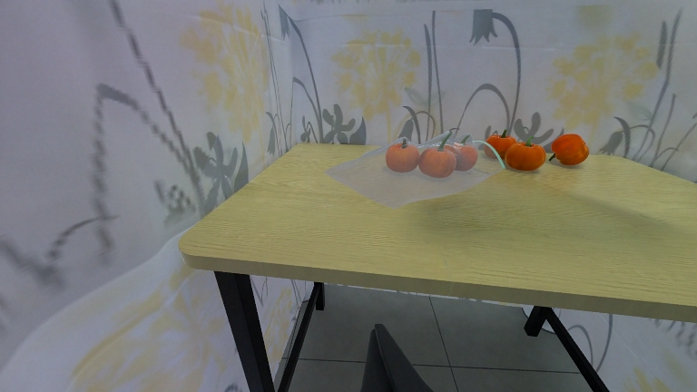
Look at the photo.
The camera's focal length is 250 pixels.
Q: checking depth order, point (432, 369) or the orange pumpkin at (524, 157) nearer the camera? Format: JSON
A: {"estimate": "orange pumpkin at (524, 157)"}
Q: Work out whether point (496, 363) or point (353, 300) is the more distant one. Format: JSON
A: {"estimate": "point (353, 300)"}
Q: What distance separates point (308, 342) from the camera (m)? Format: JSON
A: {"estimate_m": 0.996}
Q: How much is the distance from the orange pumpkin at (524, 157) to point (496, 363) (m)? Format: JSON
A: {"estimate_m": 0.791}
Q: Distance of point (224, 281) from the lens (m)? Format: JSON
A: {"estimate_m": 0.400}
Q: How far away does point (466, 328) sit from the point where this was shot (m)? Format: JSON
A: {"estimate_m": 1.056}
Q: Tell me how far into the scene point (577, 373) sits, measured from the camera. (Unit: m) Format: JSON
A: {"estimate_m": 0.898}
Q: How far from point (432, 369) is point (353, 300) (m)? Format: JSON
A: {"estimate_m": 0.413}
